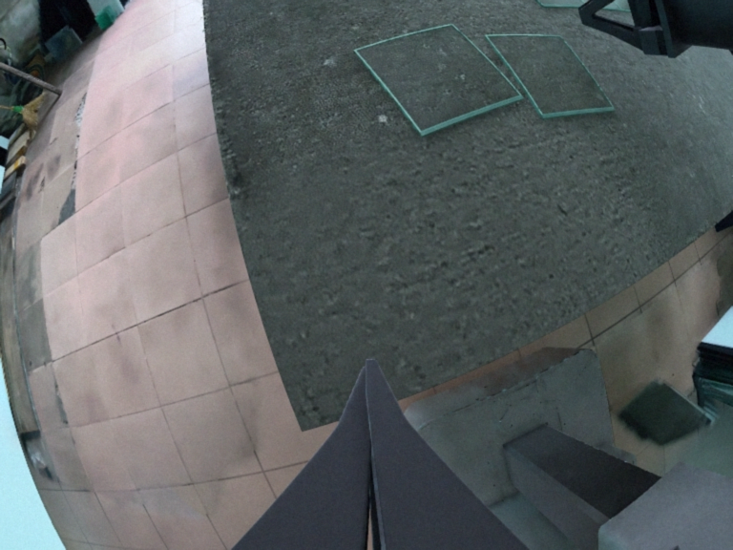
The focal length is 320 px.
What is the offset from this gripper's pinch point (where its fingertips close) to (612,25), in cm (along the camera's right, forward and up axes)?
(21.2, 6.2, 24.8)

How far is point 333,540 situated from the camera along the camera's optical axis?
0.034 m

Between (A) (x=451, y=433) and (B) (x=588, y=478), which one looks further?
(A) (x=451, y=433)

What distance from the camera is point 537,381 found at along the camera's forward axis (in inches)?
24.80

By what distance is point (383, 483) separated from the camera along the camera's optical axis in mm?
43

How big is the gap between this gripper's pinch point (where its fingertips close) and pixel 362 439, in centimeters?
4.1

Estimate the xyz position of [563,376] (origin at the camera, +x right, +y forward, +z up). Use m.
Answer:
(0.458, 0.632, -0.236)

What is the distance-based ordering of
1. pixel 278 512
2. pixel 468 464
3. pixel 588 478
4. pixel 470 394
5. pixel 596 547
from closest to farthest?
pixel 278 512, pixel 596 547, pixel 588 478, pixel 468 464, pixel 470 394

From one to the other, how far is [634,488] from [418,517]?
1.664 feet

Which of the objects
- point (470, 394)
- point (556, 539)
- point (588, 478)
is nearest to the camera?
point (588, 478)

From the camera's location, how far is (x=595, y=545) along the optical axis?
10.24 inches

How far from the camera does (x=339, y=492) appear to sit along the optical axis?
0.145 feet

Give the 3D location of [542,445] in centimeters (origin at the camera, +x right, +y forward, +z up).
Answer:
(35.7, 52.7, -34.5)

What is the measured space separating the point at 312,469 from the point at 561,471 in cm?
58.1

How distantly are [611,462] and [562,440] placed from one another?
152mm

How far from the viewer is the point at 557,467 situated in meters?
0.427

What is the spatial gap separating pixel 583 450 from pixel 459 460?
0.268 m

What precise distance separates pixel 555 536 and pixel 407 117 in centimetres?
73.7

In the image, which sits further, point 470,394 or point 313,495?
point 470,394

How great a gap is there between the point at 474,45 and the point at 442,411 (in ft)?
2.162

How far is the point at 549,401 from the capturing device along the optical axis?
2.047 feet

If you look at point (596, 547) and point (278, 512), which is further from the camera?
point (596, 547)

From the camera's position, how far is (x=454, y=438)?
61.1 cm

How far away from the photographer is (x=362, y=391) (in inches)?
3.14

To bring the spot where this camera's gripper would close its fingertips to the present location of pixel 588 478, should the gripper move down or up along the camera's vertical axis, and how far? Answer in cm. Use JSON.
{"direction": "down", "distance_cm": 28.7}

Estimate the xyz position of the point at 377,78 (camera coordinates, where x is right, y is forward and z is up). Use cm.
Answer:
(0.8, 21.1, 14.6)

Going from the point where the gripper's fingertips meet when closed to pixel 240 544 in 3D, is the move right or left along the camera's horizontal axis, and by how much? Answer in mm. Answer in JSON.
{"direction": "left", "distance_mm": 18}
